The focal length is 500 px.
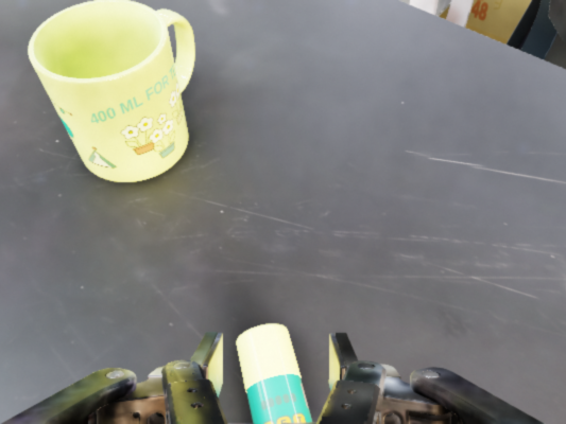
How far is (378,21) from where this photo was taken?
486mm

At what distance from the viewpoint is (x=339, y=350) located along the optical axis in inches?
6.97

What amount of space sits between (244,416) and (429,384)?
16.0 centimetres

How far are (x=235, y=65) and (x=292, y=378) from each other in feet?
0.962

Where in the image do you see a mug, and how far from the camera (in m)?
(95, 57), 0.365 m

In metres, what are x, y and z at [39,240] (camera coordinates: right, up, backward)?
(-0.166, -0.019, -0.341)

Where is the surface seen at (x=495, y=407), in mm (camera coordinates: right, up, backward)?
(53, -49, -126)

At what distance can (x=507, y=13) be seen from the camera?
1.355 meters

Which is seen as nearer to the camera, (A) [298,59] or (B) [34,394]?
(B) [34,394]

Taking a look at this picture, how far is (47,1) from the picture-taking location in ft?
1.671

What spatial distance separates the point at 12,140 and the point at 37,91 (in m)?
0.058

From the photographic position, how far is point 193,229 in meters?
0.346

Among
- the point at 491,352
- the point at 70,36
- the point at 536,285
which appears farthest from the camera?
the point at 70,36

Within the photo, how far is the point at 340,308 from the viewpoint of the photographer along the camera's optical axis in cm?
31.1

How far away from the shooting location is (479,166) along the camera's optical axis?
1.239 ft

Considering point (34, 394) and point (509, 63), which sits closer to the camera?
point (34, 394)

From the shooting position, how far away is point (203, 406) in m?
0.115

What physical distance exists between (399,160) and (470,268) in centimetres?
10.0
